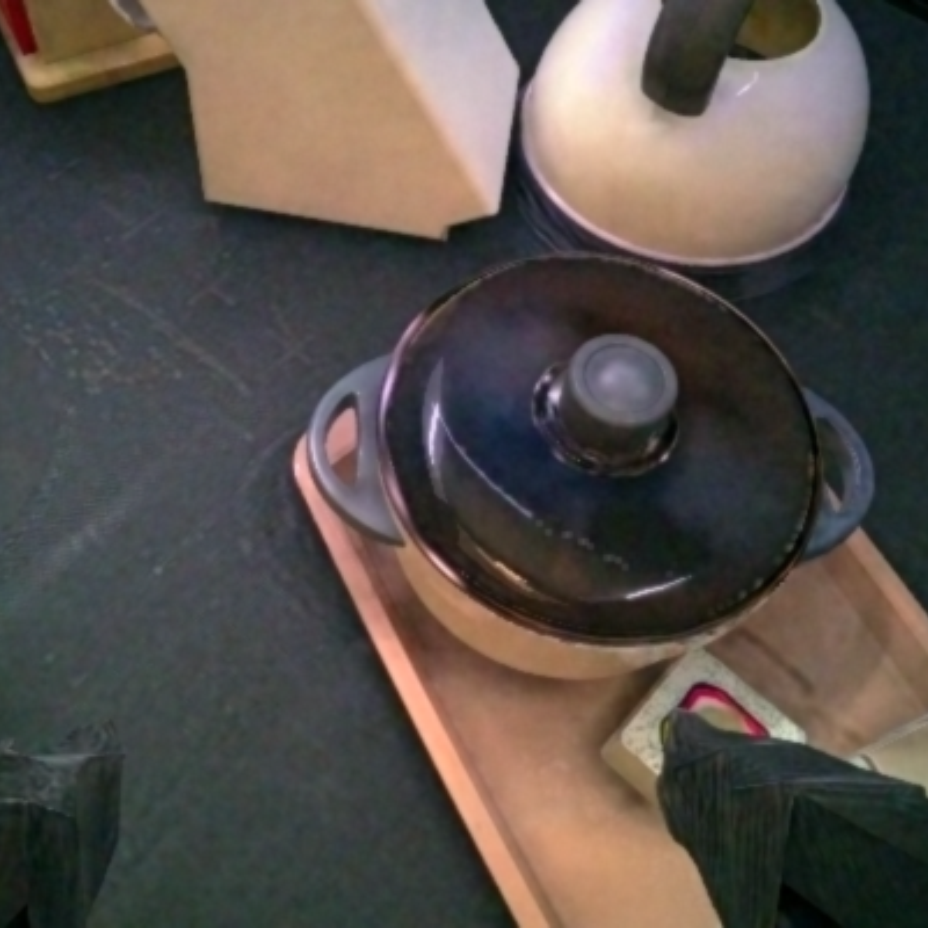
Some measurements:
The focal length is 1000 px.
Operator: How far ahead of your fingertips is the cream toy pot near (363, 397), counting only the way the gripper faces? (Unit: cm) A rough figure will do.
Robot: Approx. 16 cm.
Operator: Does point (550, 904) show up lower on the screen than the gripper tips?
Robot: Yes.
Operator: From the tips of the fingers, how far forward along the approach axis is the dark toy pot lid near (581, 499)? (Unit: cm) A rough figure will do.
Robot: Approx. 12 cm.
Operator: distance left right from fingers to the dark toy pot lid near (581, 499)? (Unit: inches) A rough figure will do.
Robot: Right: 2 in.
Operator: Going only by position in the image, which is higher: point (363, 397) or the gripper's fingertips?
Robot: Point (363, 397).
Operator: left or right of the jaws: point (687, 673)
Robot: Right.
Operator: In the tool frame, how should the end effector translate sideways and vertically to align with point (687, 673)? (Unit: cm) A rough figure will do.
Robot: Right: 9 cm, then down: 7 cm.
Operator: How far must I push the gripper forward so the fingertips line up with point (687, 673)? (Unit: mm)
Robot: Approx. 133 mm.
